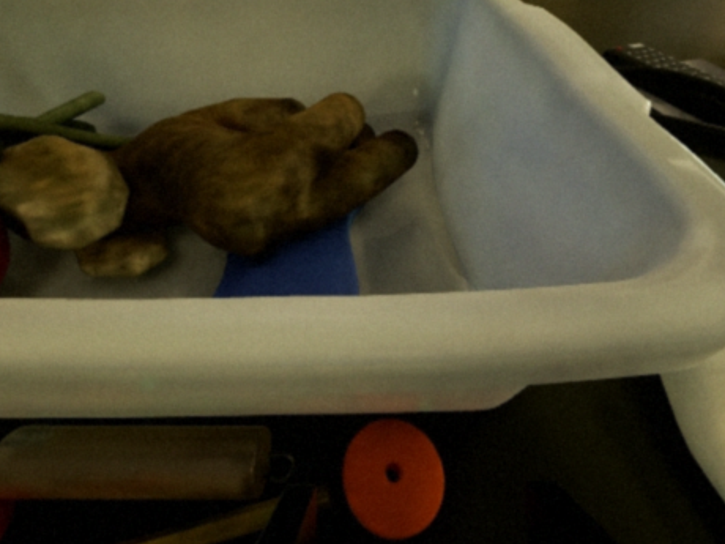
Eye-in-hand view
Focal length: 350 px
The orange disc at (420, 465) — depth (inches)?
4.8
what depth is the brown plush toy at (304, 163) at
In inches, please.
5.9
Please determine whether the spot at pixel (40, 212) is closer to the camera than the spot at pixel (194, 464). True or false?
false
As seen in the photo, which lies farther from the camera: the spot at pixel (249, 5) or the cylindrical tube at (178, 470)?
spot at pixel (249, 5)
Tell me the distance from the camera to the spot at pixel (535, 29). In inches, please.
5.4
